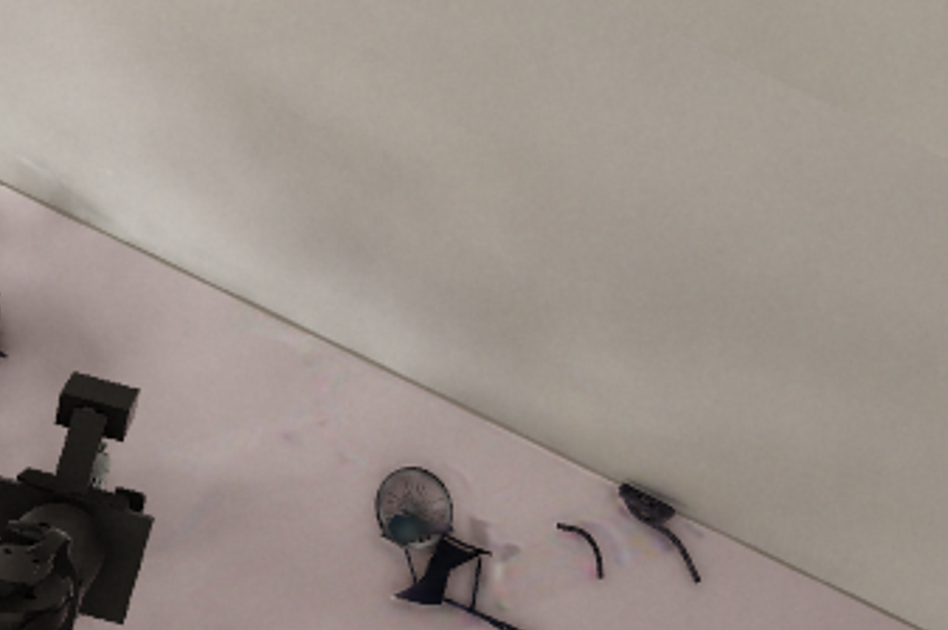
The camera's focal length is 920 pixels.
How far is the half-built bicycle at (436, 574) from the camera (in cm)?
77.1
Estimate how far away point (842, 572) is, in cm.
79.3
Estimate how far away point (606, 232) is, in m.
0.550
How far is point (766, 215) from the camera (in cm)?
48.3
